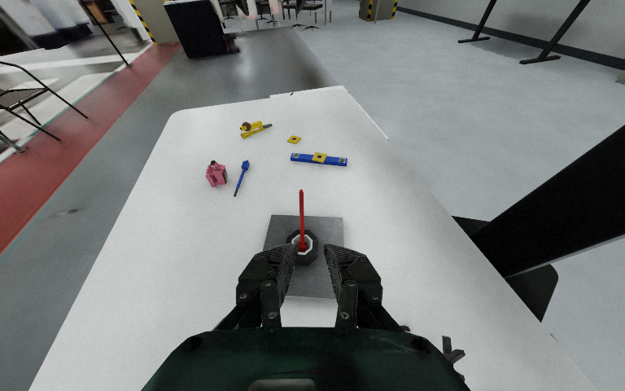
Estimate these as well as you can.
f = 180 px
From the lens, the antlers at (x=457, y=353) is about 13 cm away.
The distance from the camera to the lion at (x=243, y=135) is 49 cm.
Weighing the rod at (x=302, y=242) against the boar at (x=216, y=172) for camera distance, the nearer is the rod.
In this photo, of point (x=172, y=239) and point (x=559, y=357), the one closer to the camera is point (x=559, y=357).
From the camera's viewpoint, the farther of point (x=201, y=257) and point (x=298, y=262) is point (x=201, y=257).
